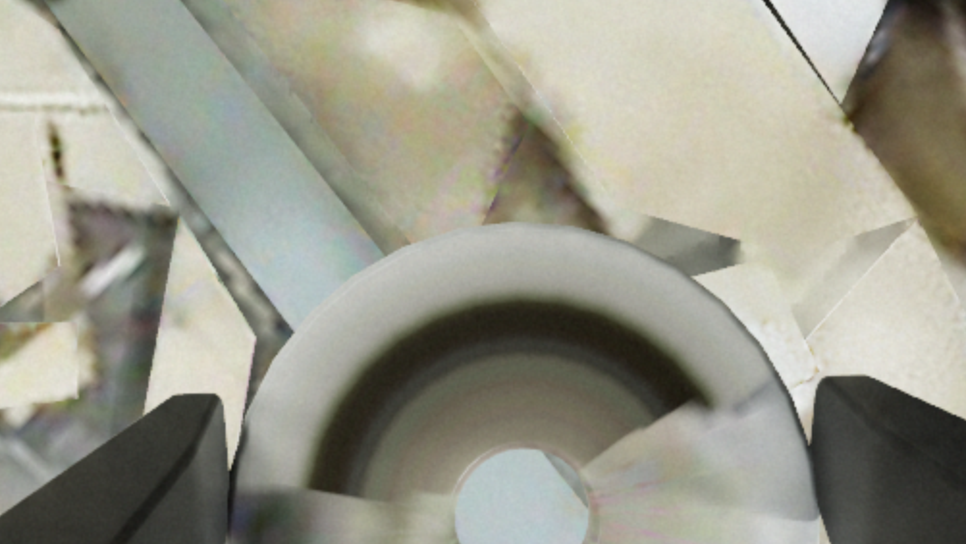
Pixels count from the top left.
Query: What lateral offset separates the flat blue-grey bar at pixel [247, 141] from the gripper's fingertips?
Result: Left 0.03 metres
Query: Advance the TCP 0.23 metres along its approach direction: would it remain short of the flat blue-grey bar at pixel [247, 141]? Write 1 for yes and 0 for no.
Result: 0
